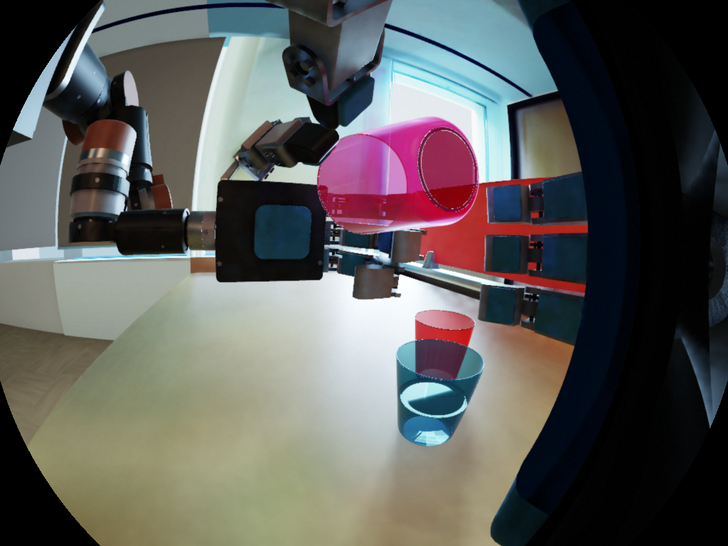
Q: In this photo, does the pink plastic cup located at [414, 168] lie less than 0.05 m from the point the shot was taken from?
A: no
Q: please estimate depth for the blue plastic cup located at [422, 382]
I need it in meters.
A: around 0.178 m
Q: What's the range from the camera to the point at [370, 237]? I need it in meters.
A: around 0.271 m
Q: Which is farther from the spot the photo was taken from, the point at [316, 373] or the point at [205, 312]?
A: the point at [205, 312]
